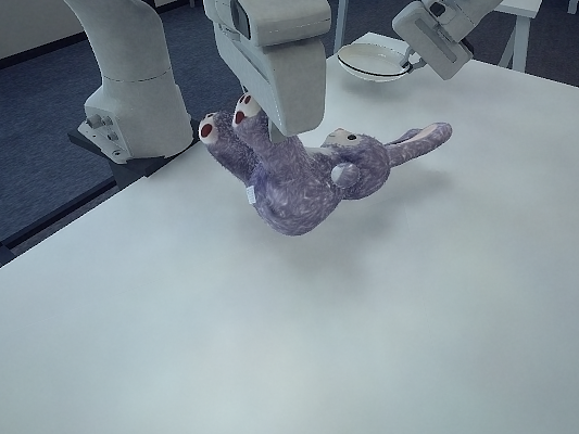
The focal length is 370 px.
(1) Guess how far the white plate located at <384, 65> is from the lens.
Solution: The camera is 36.6 in from the white plate located at <384, 65>.
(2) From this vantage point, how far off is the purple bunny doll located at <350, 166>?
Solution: Looks like 16.8 in.
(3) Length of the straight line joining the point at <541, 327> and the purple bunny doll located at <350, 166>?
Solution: 13.2 in
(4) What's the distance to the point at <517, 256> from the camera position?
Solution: 22.0 in.
